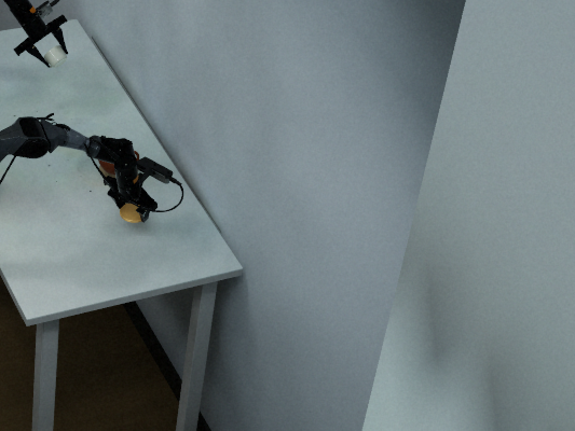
| nearest pick (the spot at pixel (369, 140), the spot at pixel (126, 318)) | spot at pixel (369, 140) |
| nearest pick (the spot at pixel (60, 324), the spot at pixel (100, 207)) | spot at pixel (100, 207) |
| the spot at pixel (188, 404) z-depth (m) | 4.4 |
| straight-line distance the spot at pixel (60, 324) to the spot at pixel (226, 300) (m) | 0.8 |
| Euclidean the spot at pixel (369, 140)–the spot at pixel (126, 318) (m) | 1.8 |
| the spot at pixel (226, 300) camera range (m) | 4.3 |
| the spot at pixel (100, 207) ↔ the spot at pixel (188, 156) distance (m) | 0.3 |
